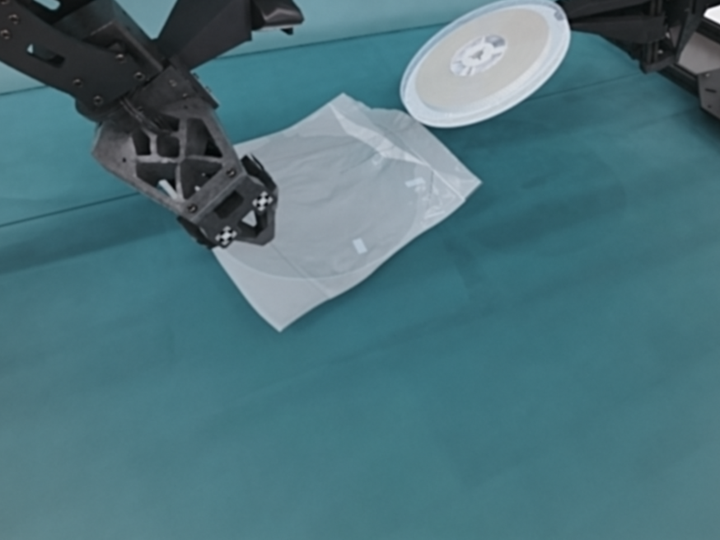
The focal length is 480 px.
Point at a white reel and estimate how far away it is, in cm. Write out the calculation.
Location: (533, 52)
Opposite edges: (406, 107), (565, 16)
Size in pixels = √((565 − 406)² + (107 − 16)²) = 183 px
Real size ≈ 17.5 cm
Distance = focal length × real size ÷ size in pixels = 480 × 17.5 ÷ 183 = 45.9 cm
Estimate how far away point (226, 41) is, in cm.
27.7
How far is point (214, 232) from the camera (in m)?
0.28
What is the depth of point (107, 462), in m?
0.28
